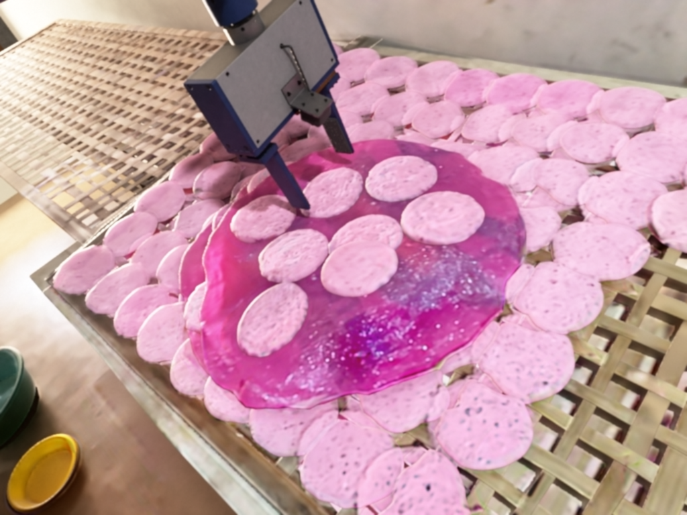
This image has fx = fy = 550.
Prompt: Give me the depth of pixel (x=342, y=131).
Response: 630mm

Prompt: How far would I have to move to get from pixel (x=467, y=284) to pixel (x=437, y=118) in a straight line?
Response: 309mm

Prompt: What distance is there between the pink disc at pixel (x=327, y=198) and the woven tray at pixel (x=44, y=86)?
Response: 1174mm

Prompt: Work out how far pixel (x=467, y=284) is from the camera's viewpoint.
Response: 509mm

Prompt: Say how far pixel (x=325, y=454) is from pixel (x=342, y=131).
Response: 356mm

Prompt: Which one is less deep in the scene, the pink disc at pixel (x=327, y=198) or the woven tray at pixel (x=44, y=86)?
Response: the pink disc

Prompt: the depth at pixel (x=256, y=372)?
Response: 510mm

